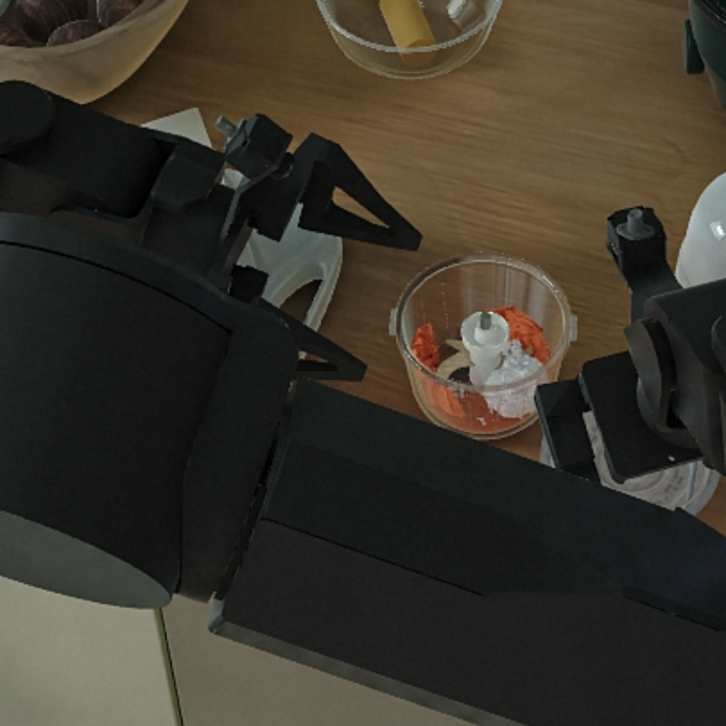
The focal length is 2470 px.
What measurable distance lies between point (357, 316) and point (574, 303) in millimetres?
133

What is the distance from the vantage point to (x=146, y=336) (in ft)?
2.758

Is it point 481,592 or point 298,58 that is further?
point 298,58

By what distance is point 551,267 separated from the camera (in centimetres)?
152.5

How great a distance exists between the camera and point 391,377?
4.848 ft

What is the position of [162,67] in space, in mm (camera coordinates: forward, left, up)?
(1645, 133, 197)

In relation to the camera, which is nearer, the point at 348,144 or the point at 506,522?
the point at 506,522

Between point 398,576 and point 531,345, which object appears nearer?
point 398,576

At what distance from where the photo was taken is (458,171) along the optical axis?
5.177 ft

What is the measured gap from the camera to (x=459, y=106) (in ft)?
5.291

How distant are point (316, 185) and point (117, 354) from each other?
0.630 metres

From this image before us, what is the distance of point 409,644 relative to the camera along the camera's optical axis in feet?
2.829

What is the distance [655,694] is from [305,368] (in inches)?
22.48

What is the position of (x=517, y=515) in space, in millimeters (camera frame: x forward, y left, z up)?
(866, -54, -53)

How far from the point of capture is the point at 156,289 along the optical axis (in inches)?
33.40

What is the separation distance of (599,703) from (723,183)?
0.591m

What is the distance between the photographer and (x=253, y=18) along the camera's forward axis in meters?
1.670

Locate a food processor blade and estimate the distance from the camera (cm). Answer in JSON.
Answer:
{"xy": [472, 350], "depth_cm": 141.5}
